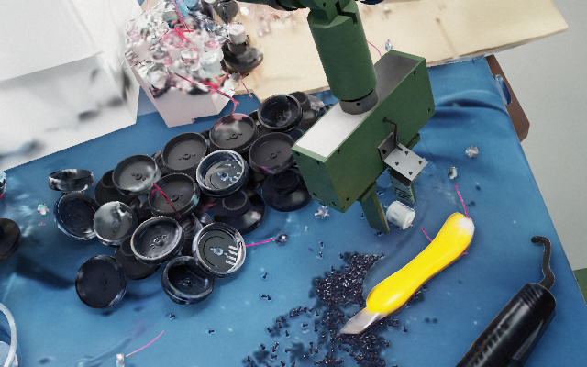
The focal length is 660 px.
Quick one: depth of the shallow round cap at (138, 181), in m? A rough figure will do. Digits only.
0.79
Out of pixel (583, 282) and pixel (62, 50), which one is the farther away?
pixel (583, 282)
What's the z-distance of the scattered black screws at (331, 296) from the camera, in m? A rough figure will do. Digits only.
0.68
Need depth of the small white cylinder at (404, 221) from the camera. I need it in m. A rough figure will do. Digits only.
0.70
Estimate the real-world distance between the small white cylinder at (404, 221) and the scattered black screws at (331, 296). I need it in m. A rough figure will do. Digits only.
0.11
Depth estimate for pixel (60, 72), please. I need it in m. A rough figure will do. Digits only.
0.82
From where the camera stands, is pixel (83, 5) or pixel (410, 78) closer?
pixel (410, 78)
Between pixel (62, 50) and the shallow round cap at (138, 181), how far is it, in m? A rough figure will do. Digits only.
0.18
